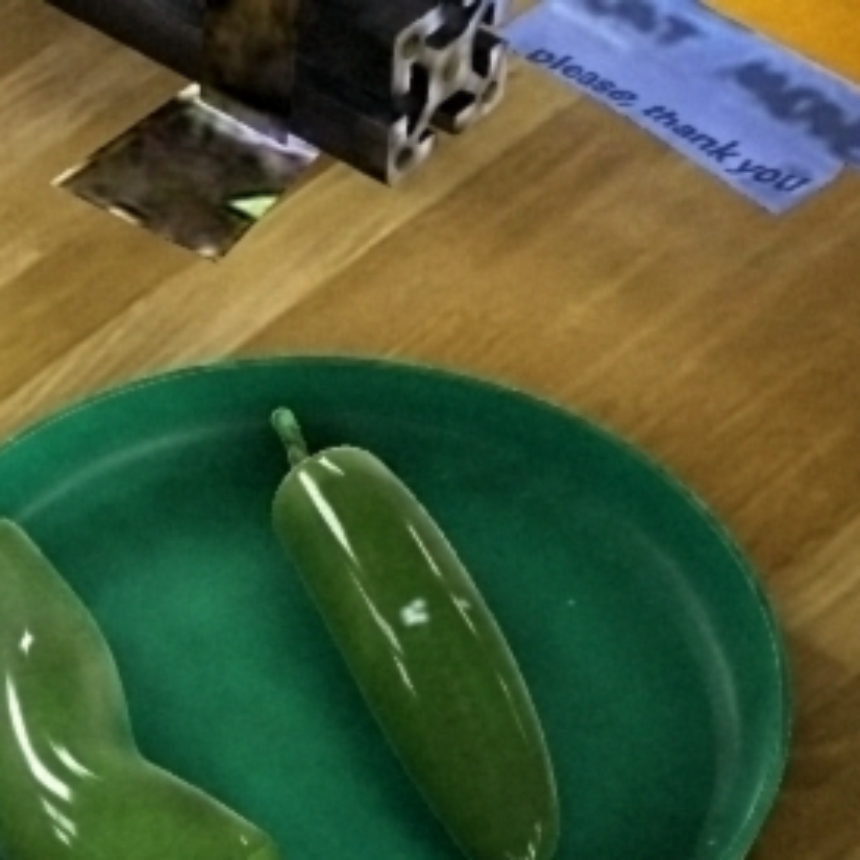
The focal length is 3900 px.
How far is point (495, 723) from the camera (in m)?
0.76
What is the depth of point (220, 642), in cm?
81.2
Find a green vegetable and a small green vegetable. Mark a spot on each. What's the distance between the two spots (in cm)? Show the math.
Green vegetable: at (73, 845), depth ≈ 73.3 cm
Small green vegetable: at (458, 680), depth ≈ 76.7 cm
Gap across the image ≈ 8.3 cm
Depth gap = 76.7 - 73.3 = 3.4 cm
Distance = √(gap across the image² + depth gap²) = √(8.3² + 3.4²) = 9.0 cm
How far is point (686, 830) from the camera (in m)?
0.77
